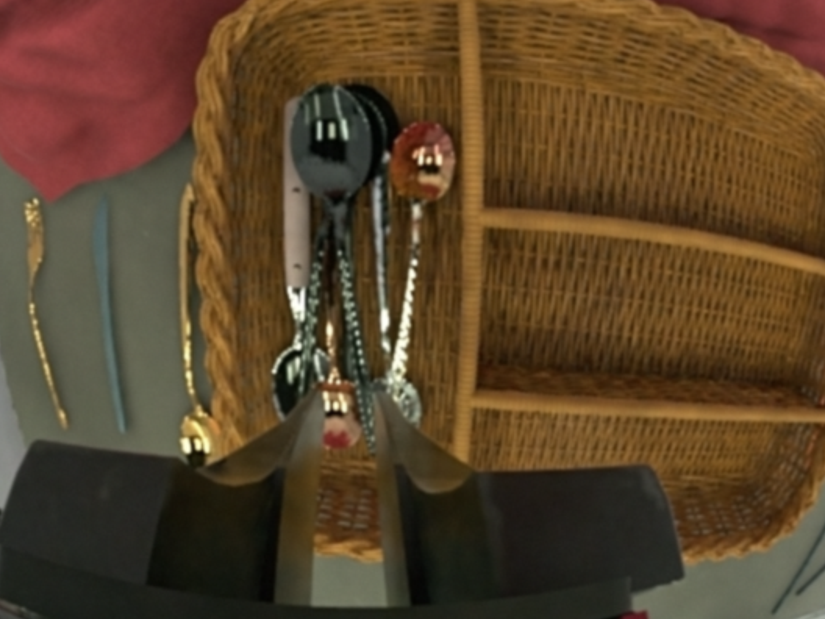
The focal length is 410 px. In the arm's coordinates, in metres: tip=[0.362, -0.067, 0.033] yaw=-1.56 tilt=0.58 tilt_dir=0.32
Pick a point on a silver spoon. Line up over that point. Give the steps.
Silver spoon: at (383, 274)
Where the gripper would land: (383, 333)
Offset right in the picture ~ -0.001 m
Offset up in the picture ~ 0.030 m
Picture right, in the arm's axes = (cos(yaw), sin(yaw)) = (cos(-1.56), sin(-1.56)) = (0.011, -1.000)
Picture up, in the arm's axes = (-sin(yaw), cos(yaw)) = (1.000, 0.011)
Move = offset right * picture right + offset up * picture up = -0.001 * (0.011, -1.000) + 0.030 * (1.000, 0.011) = (0.030, 0.001) m
New position = tip + move = (0.362, -0.067) + (0.030, 0.001) = (0.392, -0.066) m
Distance to move = sqrt(0.030**2 + 0.001**2) = 0.030 m
Lined up before moving (within 0.02 m)? 0.030 >= 0.02, so no
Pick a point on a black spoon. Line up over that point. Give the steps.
Black spoon: at (335, 172)
Where the gripper would land: (383, 333)
Offset right in the picture ~ -0.027 m
Offset up in the picture ~ 0.081 m
Picture right, in the arm's axes = (cos(yaw), sin(yaw)) = (cos(-1.56), sin(-1.56)) = (0.011, -1.000)
Picture up, in the arm's axes = (-sin(yaw), cos(yaw)) = (1.000, 0.011)
Move = offset right * picture right + offset up * picture up = -0.027 * (0.011, -1.000) + 0.081 * (1.000, 0.011) = (0.081, 0.028) m
New position = tip + move = (0.362, -0.067) + (0.081, 0.028) = (0.443, -0.039) m
Distance to move = sqrt(0.081**2 + 0.028**2) = 0.086 m
Lined up before moving (within 0.02 m)? 0.086 >= 0.02, so no
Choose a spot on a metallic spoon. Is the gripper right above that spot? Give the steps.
Metallic spoon: at (425, 172)
Where the gripper would land: (383, 333)
Offset right in the picture ~ 0.017 m
Offset up in the picture ~ 0.083 m
Picture right, in the arm's axes = (cos(yaw), sin(yaw)) = (cos(-1.56), sin(-1.56)) = (0.011, -1.000)
Picture up, in the arm's axes = (-sin(yaw), cos(yaw)) = (1.000, 0.011)
Move = offset right * picture right + offset up * picture up = 0.017 * (0.011, -1.000) + 0.083 * (1.000, 0.011) = (0.083, -0.016) m
New position = tip + move = (0.362, -0.067) + (0.083, -0.016) = (0.445, -0.083) m
Distance to move = sqrt(0.083**2 + (-0.016)**2) = 0.085 m
Lined up (within 0.02 m)? 0.085 >= 0.02, so no
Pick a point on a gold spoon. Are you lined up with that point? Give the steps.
Gold spoon: at (199, 444)
Where the gripper would land: (383, 333)
Offset right in the picture ~ -0.139 m
Offset up in the picture ~ -0.100 m
Picture right, in the arm's axes = (cos(yaw), sin(yaw)) = (cos(-1.56), sin(-1.56)) = (0.011, -1.000)
Picture up, in the arm's axes = (-sin(yaw), cos(yaw)) = (1.000, 0.011)
Move = offset right * picture right + offset up * picture up = -0.139 * (0.011, -1.000) + (-0.100) * (1.000, 0.011) = (-0.102, 0.138) m
New position = tip + move = (0.362, -0.067) + (-0.102, 0.138) = (0.260, 0.071) m
Distance to move = sqrt((-0.102)**2 + 0.138**2) = 0.172 m
Lined up (within 0.02 m)? 0.172 >= 0.02, so no
